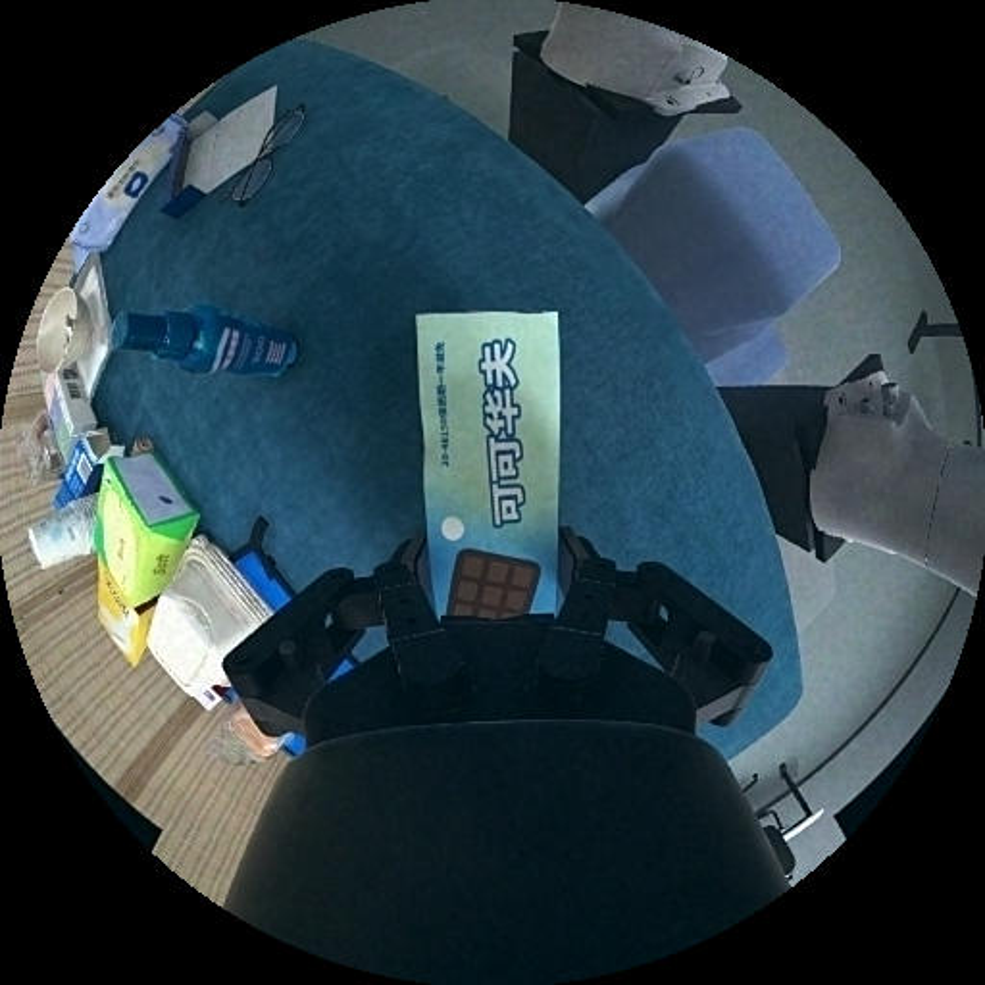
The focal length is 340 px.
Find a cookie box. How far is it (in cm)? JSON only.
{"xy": [506, 376], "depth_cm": 12.1}
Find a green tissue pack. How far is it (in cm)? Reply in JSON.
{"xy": [126, 541], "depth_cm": 18.9}
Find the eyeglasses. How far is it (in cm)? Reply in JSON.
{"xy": [254, 187], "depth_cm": 17.2}
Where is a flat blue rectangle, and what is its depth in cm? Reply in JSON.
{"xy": [264, 574], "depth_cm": 26.4}
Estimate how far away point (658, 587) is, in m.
0.094
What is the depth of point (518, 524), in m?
0.136
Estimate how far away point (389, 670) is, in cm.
6.6
